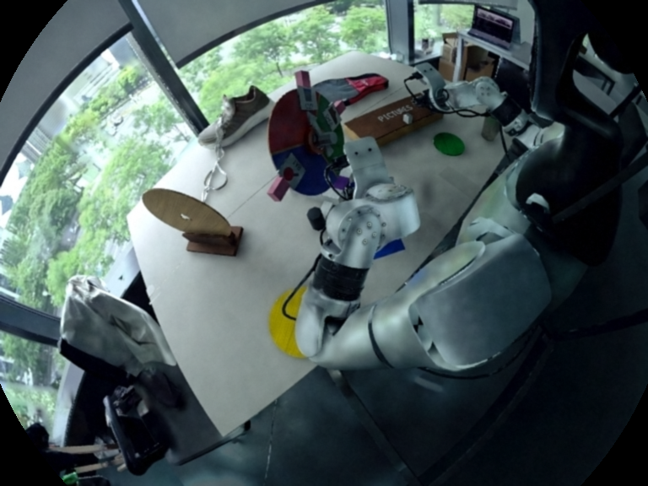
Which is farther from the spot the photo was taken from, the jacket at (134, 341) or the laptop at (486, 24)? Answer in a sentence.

The farther one is the laptop.

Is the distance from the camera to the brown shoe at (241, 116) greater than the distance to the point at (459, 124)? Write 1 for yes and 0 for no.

1

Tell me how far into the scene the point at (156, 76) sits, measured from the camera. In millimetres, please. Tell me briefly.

Somewhere near 596 millimeters.

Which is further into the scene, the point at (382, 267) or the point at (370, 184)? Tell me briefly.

Probably the point at (382, 267).

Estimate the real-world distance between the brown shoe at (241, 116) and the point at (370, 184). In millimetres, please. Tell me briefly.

About 549 millimeters apart.

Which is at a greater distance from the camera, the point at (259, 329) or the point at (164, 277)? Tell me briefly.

The point at (164, 277).

